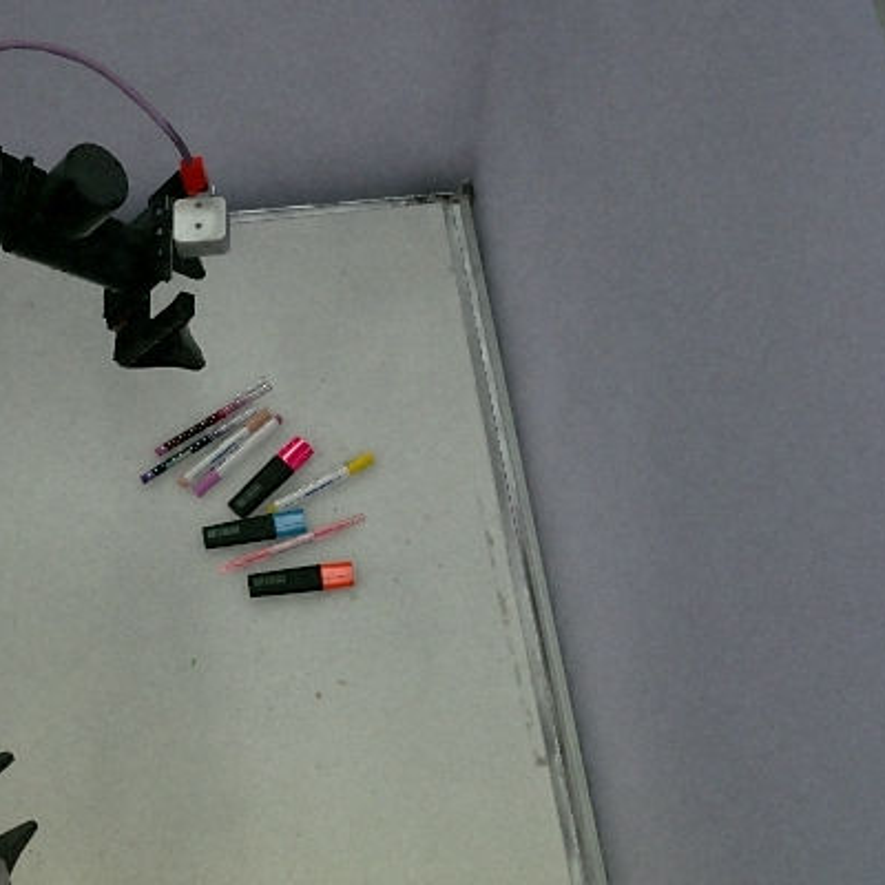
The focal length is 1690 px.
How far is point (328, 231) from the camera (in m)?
1.896
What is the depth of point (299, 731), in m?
1.616
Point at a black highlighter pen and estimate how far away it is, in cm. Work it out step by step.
Location: (264, 580)
Opposite edges: (247, 585), (322, 577)
Size in pixels = √((322 - 247)² + (585 - 577)²) = 75 px
Real size ≈ 7.5 cm
Distance from the camera = focal length · real size / size in pixels = 1690 · 7.5 / 75 = 169.0 cm
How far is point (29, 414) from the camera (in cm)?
179.5
